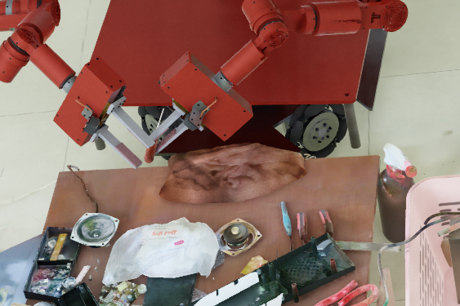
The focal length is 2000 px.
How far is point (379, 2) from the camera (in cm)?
367.6
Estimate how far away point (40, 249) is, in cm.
382.5
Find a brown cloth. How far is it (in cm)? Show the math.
Position in the image: (239, 171)
Endpoints: (163, 184), (303, 161)
Span in the image = √((303 - 163)² + (184 - 161)²) = 142 px
Real span ≈ 27.6 cm
Distance = focal length × real span / span in the image = 2000 × 27.6 / 142 = 388.7 cm
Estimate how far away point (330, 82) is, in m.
3.871
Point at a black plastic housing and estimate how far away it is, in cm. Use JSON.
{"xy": [314, 256], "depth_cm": 367.4}
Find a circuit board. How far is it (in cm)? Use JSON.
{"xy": [119, 296], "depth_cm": 371.1}
